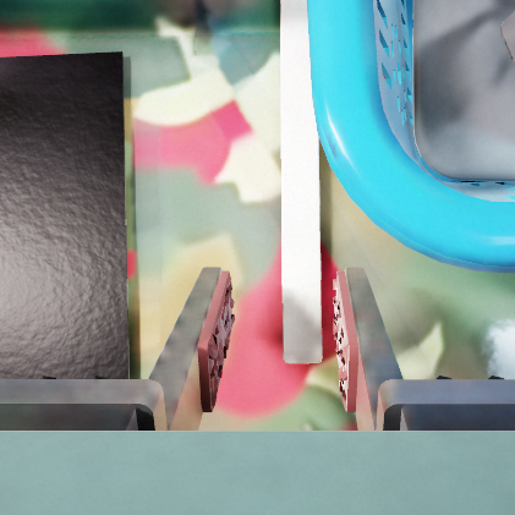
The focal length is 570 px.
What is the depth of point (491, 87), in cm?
15.7
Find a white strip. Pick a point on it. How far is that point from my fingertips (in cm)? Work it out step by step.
Where the fingertips would meet: at (283, 297), depth ≈ 15.4 cm
White strip: at (306, 245), depth ≈ 17.2 cm
Forward = object depth − fingertip depth = 17.2 − 15.4 = 1.8 cm
Right of the fingertips ≈ 0.6 cm
Down from the fingertips ≈ -1.5 cm
Distance = √(forward² + right² + down²) = √(1.8² + 0.6² + (-1.5)²) = 2.4 cm
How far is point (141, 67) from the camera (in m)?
0.184
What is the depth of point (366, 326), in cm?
12.0
